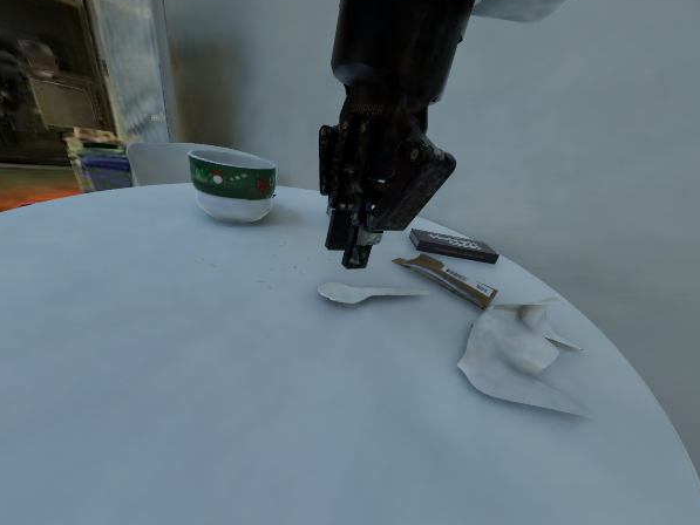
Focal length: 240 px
How far is the brown wrapped bar at pixel (x=426, y=264) from me, looking through this camera in centimetres? Roughly is fine. 34
Guess how far the white spoon at pixel (x=347, y=293) is from the lens. Answer in centimetres. Roughly is fine. 26
Does the white crumpled napkin at pixel (x=489, y=360) fall at a range of less than 37 cm from the camera? yes
Guess how far the dark snack box at pixel (x=454, y=251) is from the lens. Answer in centimetres. Roughly is fine. 43
Pixel (x=436, y=368) is how far from the camera in centimetres? Roughly is fine. 20
dist the white spoon at pixel (x=347, y=293) to the dark snack box at pixel (x=454, y=251) in centimetres? Roughly is fine. 26
